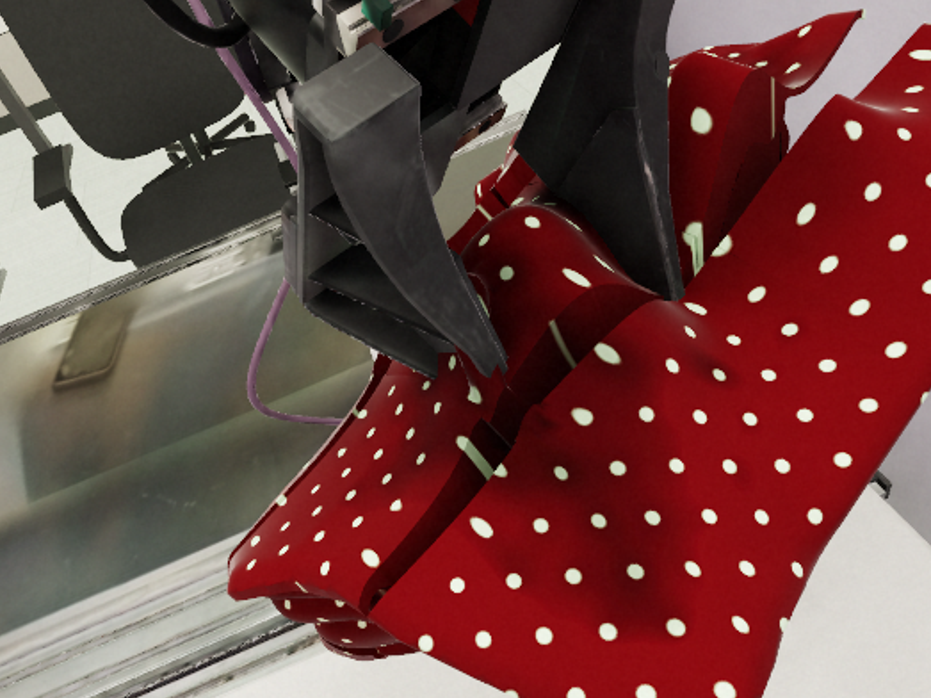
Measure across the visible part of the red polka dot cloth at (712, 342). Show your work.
Physical size ≈ 16.7 cm
Edges: (475, 209), (893, 445)
Size in the image = √((893 − 475)² + (445 − 209)²) = 480 px
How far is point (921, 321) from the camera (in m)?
0.189
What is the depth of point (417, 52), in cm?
18.1
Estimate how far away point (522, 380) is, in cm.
19.5
